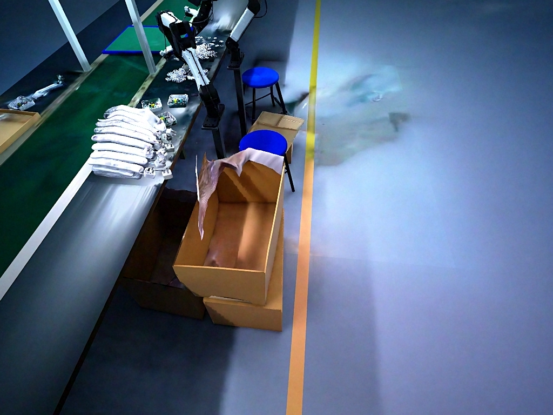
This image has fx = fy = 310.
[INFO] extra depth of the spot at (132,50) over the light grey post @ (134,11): 1.4 feet
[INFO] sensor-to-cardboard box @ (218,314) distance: 4.9 feet
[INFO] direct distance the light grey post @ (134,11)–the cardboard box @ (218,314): 5.4 feet
